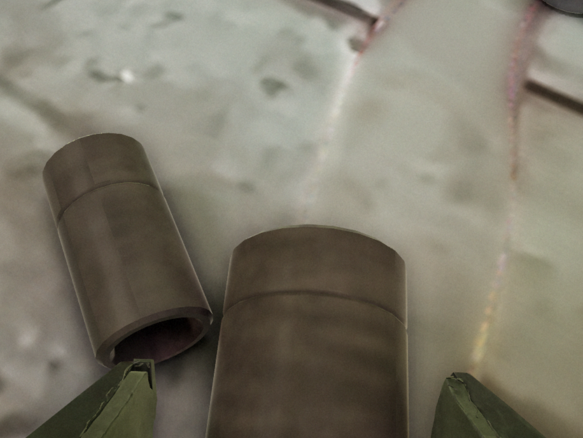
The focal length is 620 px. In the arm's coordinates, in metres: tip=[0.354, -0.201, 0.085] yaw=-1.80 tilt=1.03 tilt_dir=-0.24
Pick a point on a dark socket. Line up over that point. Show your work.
Dark socket: pixel (128, 224)
Going straight down, the gripper lands at: (290, 420)
Error right in the picture ≈ -0.031 m
Error up in the picture ≈ 0.030 m
Picture right, in the arm's axes = (cos(yaw), sin(yaw)) = (cos(-1.80), sin(-1.80)) = (-0.227, -0.974)
Picture up, in the arm's axes = (-sin(yaw), cos(yaw)) = (0.974, -0.227)
Move = error right · picture right + error up · picture up = -0.031 · (-0.227, -0.974) + 0.030 · (0.974, -0.227) = (0.036, 0.023) m
Target = tip + move = (0.354, -0.201) + (0.036, 0.023) = (0.390, -0.178) m
Length of the move = √(0.036² + 0.023²) = 0.043 m
Lined up to begin with (within 0.02 m)? 0.043 ≥ 0.02, so no
